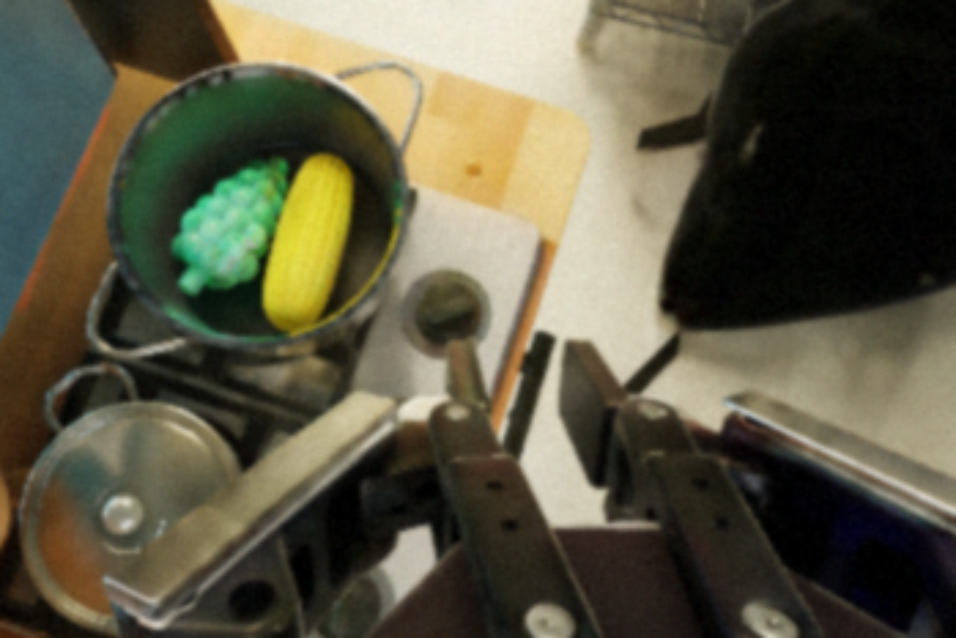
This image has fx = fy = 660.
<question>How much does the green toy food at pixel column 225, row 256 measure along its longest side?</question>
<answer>It's about 73 mm long.</answer>
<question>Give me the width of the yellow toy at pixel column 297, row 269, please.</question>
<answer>Just about 32 mm.</answer>
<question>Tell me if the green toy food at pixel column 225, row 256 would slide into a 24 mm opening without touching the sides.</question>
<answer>No</answer>
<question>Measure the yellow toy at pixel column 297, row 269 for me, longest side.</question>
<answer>It's 89 mm long.</answer>
